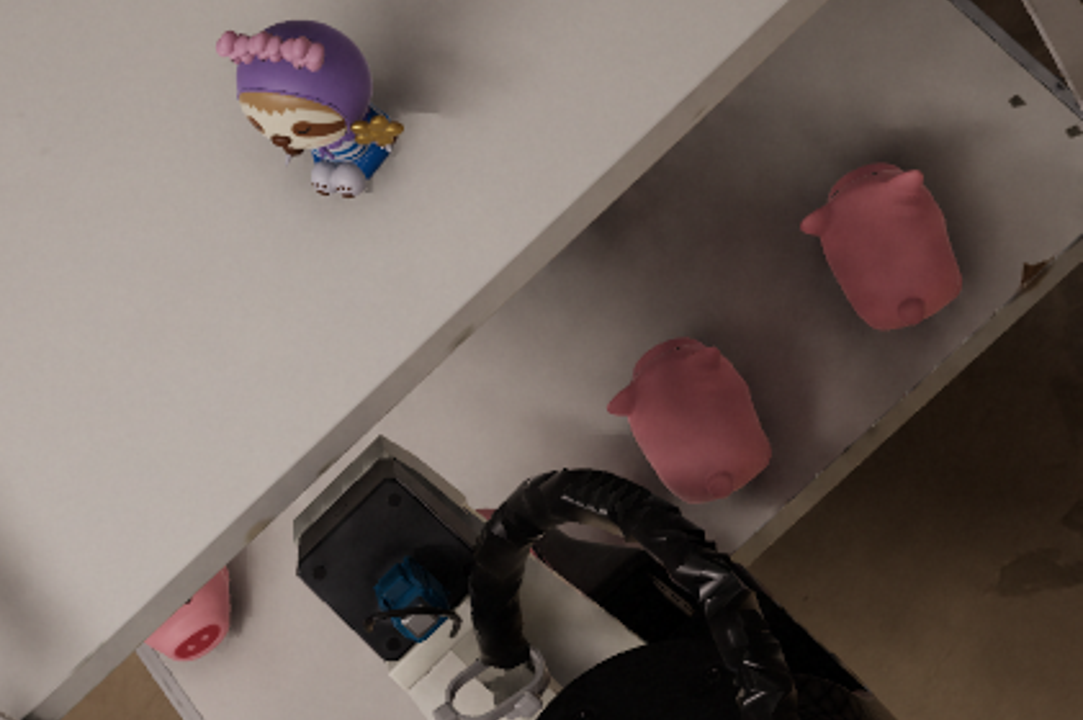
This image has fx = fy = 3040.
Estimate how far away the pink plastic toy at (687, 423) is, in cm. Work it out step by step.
True size ≈ 3.3 cm
Edges: (645, 456), (745, 380)
Size in the image = √((745 − 645)² + (456 − 380)²) = 126 px
Depth = focal length × true size ÷ size in the image = 3040 × 3.3 ÷ 126 = 79.6 cm
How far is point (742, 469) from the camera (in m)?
0.776
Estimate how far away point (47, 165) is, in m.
0.720
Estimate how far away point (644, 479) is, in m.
0.809
